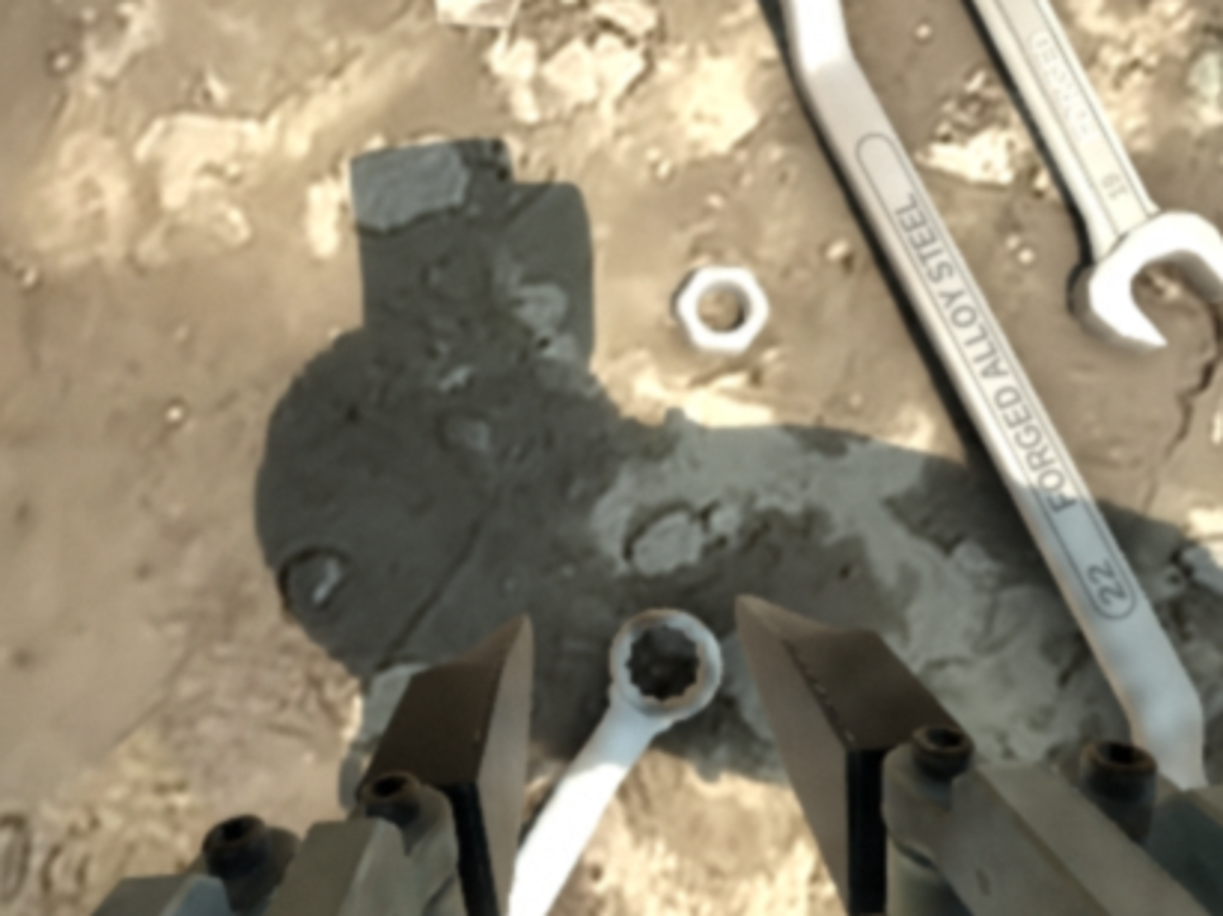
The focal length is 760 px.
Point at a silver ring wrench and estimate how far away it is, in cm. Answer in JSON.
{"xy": [546, 872], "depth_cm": 18.3}
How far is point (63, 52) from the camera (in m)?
0.208
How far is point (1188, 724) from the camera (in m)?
0.170
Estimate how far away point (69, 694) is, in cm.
19.8
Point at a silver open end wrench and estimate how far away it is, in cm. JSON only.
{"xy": [1069, 111], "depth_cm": 19.0}
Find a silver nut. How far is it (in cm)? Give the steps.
Pixel: (745, 278)
Edges: (675, 310), (769, 310)
Span in the image = 769 - 675 = 94 px
Physical span ≈ 2.3 cm
Depth = focal length × physical span / span in the image = 760 × 2.3 / 94 = 18.6 cm
